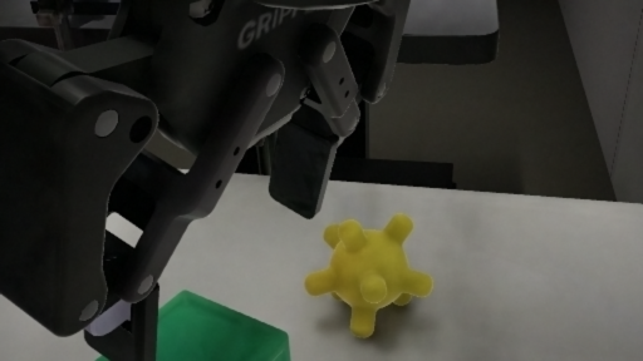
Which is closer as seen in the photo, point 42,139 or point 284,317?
point 42,139

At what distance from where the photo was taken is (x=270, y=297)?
447mm

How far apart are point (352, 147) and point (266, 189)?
0.92 meters

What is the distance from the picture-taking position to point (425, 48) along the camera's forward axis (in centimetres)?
57.1

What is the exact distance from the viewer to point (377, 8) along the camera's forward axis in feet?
0.70

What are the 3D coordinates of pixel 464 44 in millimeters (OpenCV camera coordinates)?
(118, -113, 563)

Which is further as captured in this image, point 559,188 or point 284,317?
point 559,188

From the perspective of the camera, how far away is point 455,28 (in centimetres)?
57.9

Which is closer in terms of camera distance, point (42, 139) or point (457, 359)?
point (42, 139)

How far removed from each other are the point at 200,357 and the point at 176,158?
5.811 ft

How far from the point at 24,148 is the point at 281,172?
13.8 cm

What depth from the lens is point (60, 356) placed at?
0.41 meters

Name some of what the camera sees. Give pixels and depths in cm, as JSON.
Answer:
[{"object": "yellow spiky toy", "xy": [357, 265], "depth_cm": 39.3}]

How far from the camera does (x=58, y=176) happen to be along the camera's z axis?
0.397 feet

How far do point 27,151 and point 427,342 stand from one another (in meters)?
0.32

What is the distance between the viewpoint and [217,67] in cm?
15.0

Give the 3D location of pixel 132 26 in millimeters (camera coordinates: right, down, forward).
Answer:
(-40, -33, 144)

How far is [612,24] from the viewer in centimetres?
191.4
